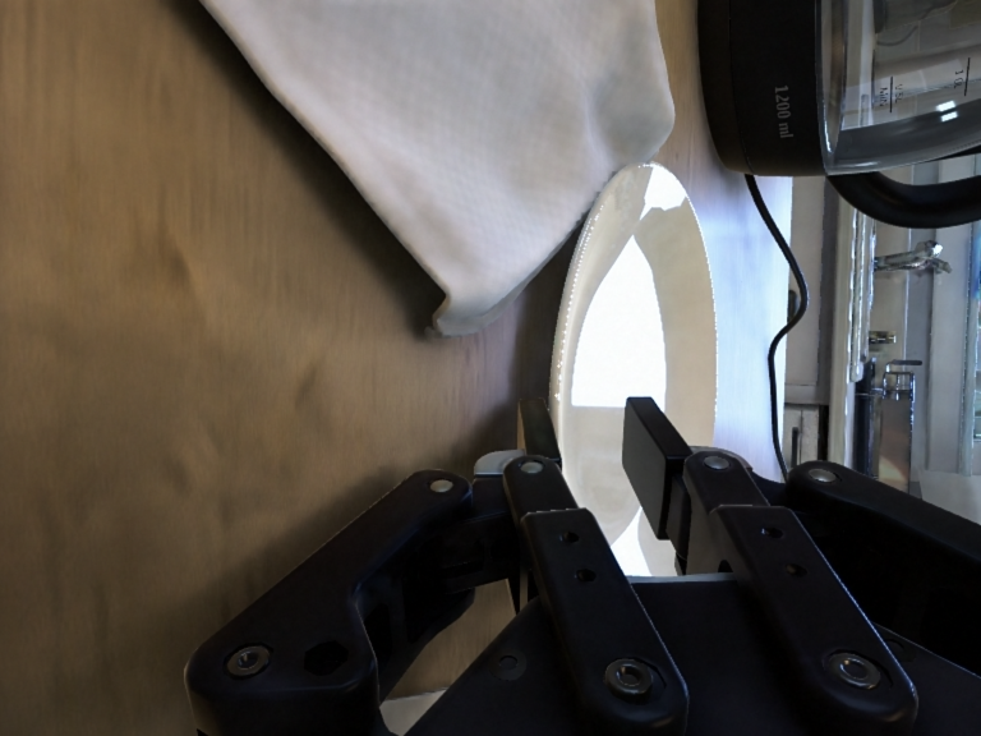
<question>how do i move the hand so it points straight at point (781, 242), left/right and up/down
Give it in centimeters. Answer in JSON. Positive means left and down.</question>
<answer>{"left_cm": -17.7, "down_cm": -1.9}</answer>
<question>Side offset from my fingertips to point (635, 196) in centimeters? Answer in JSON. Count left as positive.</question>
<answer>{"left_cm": -2.7}</answer>
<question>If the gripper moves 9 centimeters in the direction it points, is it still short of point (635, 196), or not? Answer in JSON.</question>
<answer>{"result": false}</answer>
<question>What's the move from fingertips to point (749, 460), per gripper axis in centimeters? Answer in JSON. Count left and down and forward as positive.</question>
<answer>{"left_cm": -18.1, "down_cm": 14.7, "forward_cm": 26.2}</answer>
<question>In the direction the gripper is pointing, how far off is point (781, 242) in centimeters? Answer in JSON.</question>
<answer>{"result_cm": 25.7}</answer>
